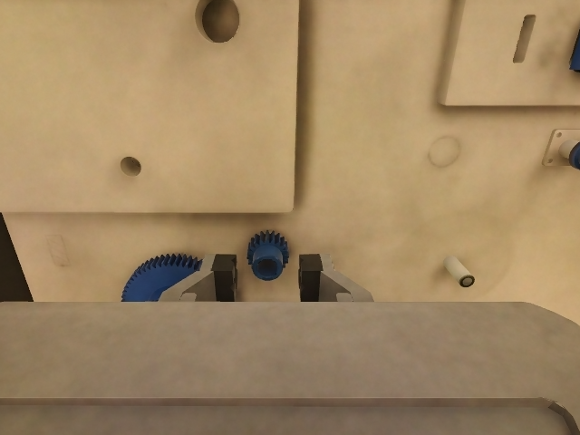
Prompt: Work out how far the small blue gear at column 275, row 258 is from the camera's viewpoint. Report lengths in inches.
Response: It's roughly 6.6 inches from the lens.

Prompt: Which is closest to the camera between the spot at pixel column 253, row 369 and the spot at pixel column 282, row 163?
Response: Going with the spot at pixel column 253, row 369.

Prompt: the depth at the spot at pixel column 140, row 430? Report lengths in inches.
Response: Its depth is about 3.0 inches.

Prompt: Can you tell me which is farther away, the spot at pixel column 542, row 405 or the spot at pixel column 95, row 280?
Response: That's the spot at pixel column 95, row 280.

Prompt: The spot at pixel column 114, row 15 — depth? Report lengths in inches.
Response: I'd say 5.0 inches.

Prompt: Range to the spot at pixel column 349, row 415? Report lengths in inches.
Response: I'd estimate 3.3 inches.

Prompt: How far apart, point to point, are the spot at pixel column 253, row 369 and the small blue gear at column 275, row 258? Report lengths in inches.
Response: About 3.1 inches, straight-line.

